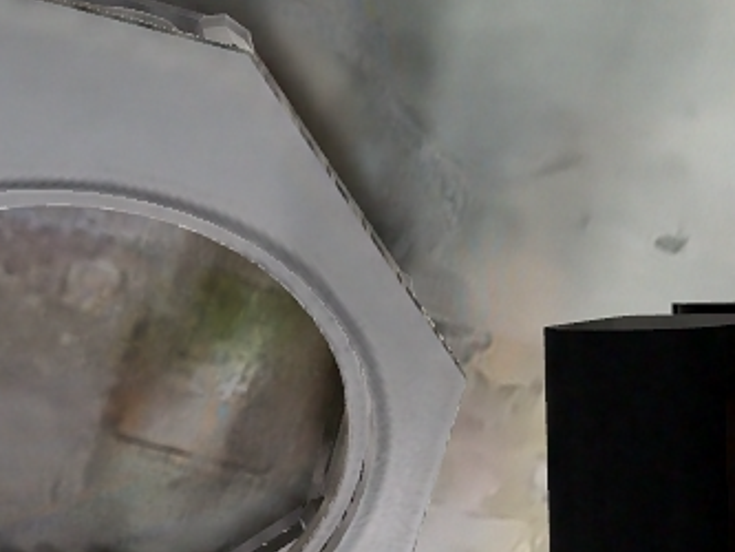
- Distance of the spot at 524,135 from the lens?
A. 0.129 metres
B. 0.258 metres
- A
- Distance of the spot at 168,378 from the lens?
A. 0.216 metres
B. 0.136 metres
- B
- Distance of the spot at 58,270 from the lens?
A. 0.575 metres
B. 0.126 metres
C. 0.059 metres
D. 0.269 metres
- B
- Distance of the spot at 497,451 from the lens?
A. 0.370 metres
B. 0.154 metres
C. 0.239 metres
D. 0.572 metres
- B
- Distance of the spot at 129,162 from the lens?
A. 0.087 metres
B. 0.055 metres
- A
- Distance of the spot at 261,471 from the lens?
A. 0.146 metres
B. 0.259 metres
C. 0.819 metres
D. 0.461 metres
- A
